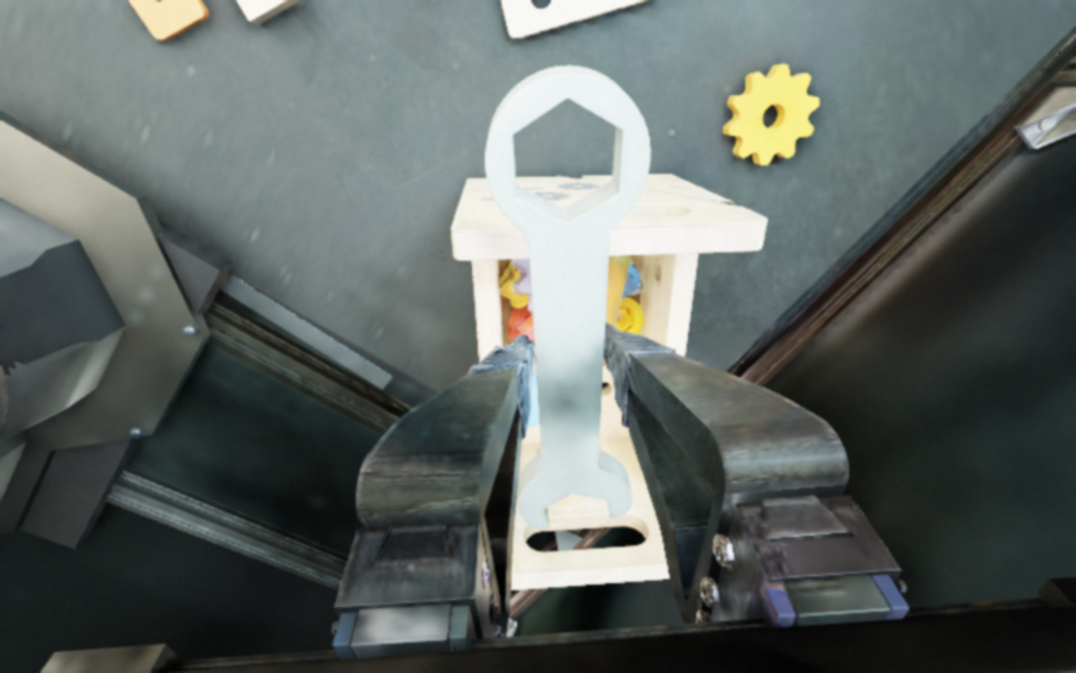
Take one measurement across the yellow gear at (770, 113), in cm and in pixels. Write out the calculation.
Physical size: about 5.1 cm
Edges: (727, 104), (809, 123)
Size in pixels = sqrt((809 - 727)^2 + (123 - 104)^2) = 84 px
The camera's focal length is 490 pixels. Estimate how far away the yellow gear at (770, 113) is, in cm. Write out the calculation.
Depth = focal length * physical size / size in pixels = 490 * 5.1 / 84 = 29.8 cm
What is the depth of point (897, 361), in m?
0.29
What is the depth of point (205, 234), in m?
0.30
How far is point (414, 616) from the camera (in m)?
0.07
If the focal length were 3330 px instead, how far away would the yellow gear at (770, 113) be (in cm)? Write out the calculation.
Depth = focal length * physical size / size in pixels = 3330 * 5.1 / 84 = 202.2 cm
